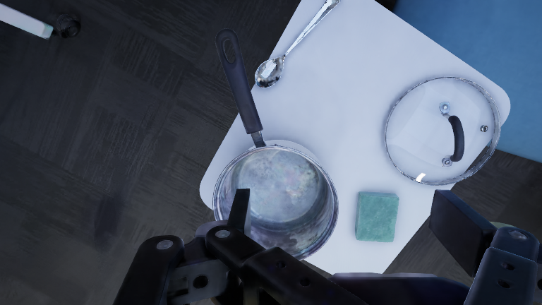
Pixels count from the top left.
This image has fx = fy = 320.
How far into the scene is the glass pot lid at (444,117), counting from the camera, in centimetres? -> 45.9 cm
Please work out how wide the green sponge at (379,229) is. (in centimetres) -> 6.4 cm
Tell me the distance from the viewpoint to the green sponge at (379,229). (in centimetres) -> 51.9 cm
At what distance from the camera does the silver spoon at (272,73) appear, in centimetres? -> 49.0 cm
